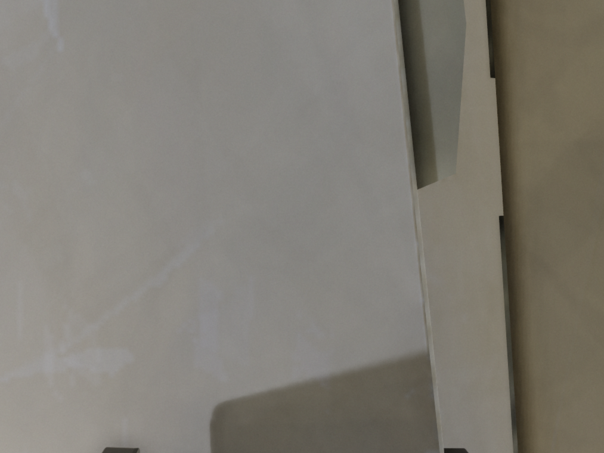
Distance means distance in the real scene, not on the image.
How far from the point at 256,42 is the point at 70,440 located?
10.6 centimetres

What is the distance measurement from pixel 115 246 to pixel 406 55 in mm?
80

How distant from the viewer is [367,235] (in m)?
0.15

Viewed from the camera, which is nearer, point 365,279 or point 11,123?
point 365,279

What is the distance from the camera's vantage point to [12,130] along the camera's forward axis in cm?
20.2

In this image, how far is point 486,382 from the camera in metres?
0.31

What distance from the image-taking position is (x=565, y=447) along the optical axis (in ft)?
1.00

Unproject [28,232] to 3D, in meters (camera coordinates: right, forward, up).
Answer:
(-0.067, 0.200, -0.001)

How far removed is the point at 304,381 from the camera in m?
0.16

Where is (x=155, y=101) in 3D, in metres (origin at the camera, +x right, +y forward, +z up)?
(-0.031, 0.173, 0.026)

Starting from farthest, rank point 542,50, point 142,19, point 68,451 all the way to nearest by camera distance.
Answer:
point 542,50 → point 68,451 → point 142,19

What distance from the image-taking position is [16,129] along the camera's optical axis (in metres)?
0.20

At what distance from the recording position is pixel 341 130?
14.7 cm

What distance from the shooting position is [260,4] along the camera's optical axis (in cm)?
15.5

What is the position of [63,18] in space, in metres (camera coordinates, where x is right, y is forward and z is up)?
(-0.055, 0.189, 0.048)

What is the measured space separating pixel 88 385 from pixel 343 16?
10.4 centimetres

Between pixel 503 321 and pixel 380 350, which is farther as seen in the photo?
pixel 503 321

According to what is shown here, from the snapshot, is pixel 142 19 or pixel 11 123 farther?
pixel 11 123

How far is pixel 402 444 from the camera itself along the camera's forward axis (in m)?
0.14

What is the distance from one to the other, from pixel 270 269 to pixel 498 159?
0.18 metres

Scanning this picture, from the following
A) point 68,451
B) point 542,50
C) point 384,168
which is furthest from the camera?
point 542,50

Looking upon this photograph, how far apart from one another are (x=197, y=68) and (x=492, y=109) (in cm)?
18.1

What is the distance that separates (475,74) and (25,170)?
182 millimetres
